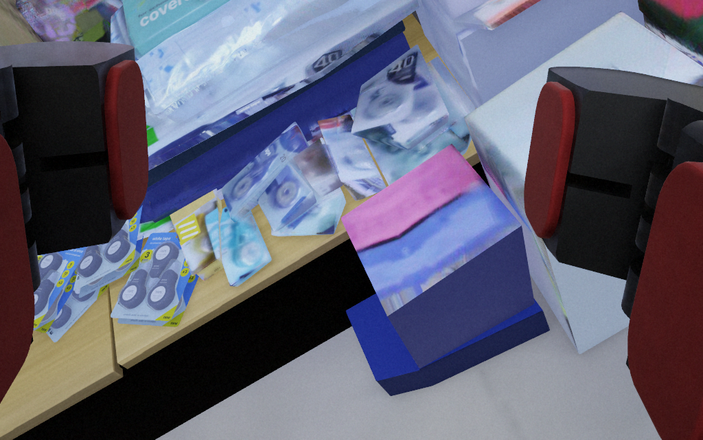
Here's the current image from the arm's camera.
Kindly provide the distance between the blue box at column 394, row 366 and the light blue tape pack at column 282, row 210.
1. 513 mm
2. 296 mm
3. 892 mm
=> 2.
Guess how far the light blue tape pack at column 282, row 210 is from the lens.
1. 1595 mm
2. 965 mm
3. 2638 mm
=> 2.
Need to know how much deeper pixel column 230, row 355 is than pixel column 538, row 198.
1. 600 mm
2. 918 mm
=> 2.
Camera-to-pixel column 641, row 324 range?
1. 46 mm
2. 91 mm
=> 2.
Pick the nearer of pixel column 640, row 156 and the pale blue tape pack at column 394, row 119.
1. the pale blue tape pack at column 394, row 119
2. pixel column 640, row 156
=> 2.
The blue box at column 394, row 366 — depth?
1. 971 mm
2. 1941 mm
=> 1.
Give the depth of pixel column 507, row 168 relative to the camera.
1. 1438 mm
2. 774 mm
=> 2.
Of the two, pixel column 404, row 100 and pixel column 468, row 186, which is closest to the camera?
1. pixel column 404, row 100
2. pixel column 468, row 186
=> 2.
